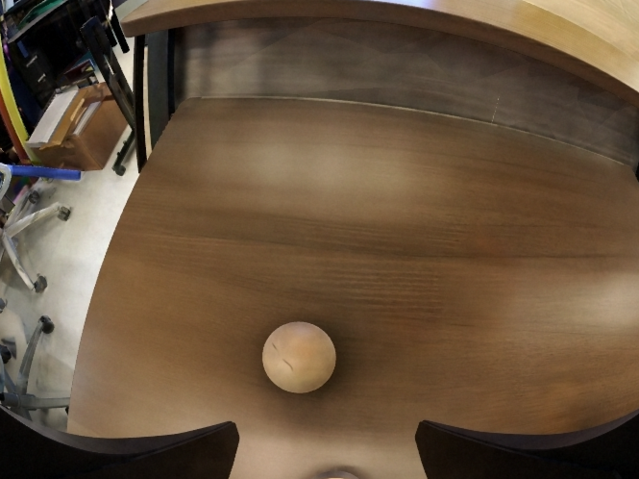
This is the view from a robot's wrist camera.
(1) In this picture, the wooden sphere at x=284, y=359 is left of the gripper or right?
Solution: Left.
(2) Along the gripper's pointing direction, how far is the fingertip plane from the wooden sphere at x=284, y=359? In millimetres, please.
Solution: Around 44 millimetres.
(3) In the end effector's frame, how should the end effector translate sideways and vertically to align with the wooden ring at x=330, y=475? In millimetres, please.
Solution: Right: 2 millimetres and down: 70 millimetres.
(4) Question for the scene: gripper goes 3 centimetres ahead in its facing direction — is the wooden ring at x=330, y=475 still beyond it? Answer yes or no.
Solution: No.
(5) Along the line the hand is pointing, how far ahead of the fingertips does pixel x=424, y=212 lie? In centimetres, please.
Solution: Around 15 centimetres.
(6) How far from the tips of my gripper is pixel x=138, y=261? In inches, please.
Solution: Around 8 inches.
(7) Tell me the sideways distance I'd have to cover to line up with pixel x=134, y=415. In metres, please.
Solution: Left: 0.13 metres.
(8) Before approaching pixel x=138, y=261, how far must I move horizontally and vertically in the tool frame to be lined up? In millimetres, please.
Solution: Left: 150 millimetres and up: 24 millimetres.
